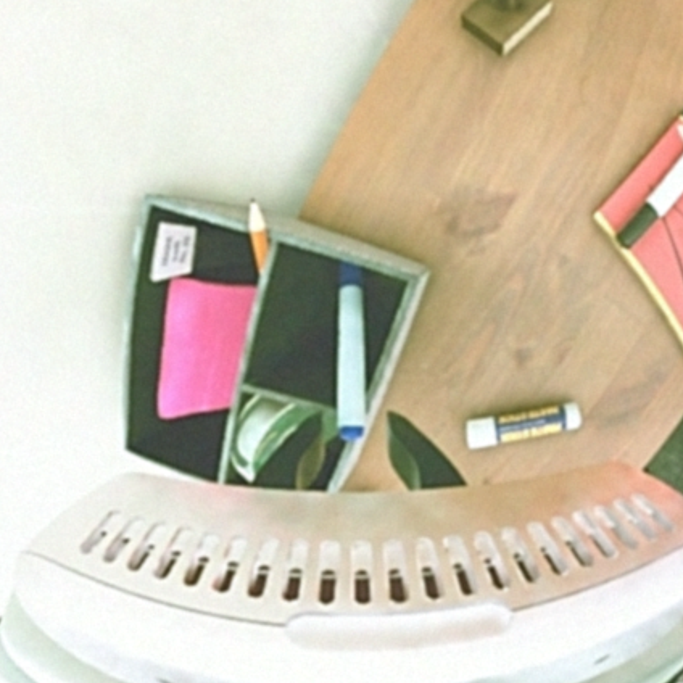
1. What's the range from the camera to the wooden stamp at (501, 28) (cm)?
16.4 centimetres
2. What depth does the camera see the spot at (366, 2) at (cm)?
19.8 centimetres
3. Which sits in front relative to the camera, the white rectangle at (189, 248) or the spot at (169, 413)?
the white rectangle at (189, 248)
